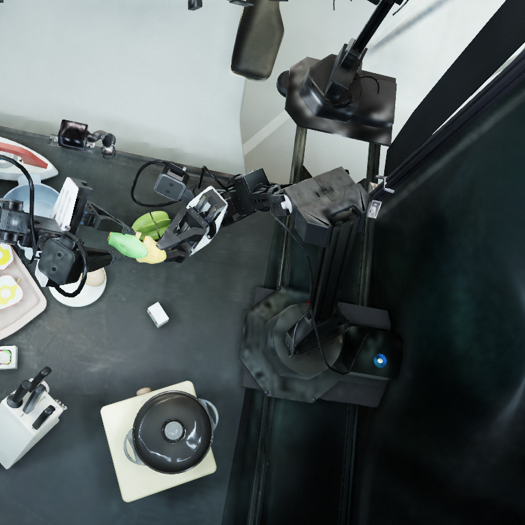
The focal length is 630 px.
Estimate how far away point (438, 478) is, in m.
0.861
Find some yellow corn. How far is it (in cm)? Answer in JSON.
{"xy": [151, 248], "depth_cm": 92.4}
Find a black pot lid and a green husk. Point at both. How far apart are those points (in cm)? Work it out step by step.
Black pot lid: at (180, 422), depth ≈ 93.4 cm
Green husk: at (124, 243), depth ≈ 91.1 cm
Offset in the image plane ≈ 27.7 cm
Depth offset = 93.4 − 91.1 = 2.3 cm
Distance = √(offset in the image plane² + depth offset²) = √(27.7² + 2.3²) = 27.8 cm
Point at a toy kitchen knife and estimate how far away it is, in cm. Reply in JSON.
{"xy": [26, 410], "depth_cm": 93.7}
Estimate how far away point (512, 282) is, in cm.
86.2
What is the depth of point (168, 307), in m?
1.159
